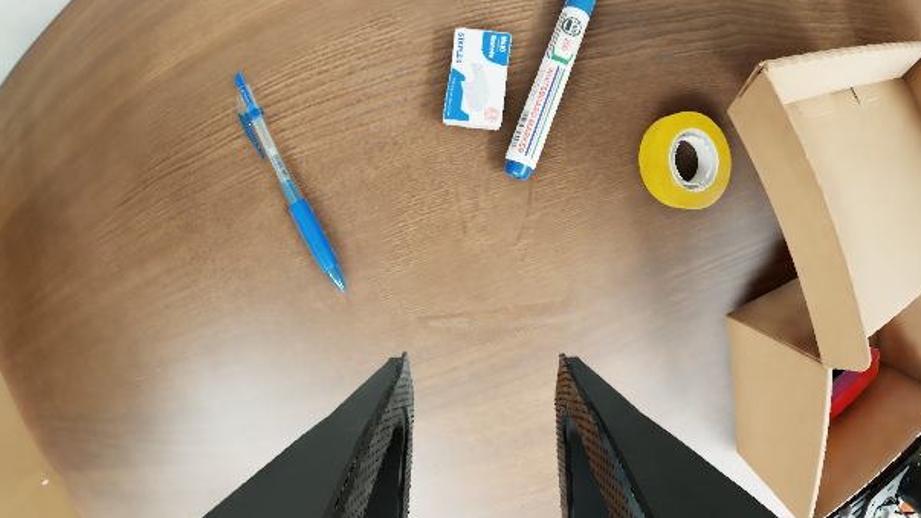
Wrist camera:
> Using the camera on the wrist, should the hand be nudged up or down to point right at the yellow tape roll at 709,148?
up
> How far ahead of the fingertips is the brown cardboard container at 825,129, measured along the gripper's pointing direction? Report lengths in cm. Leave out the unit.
10.5
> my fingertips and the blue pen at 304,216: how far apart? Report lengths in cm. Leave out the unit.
15.8
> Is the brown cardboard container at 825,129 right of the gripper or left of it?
right
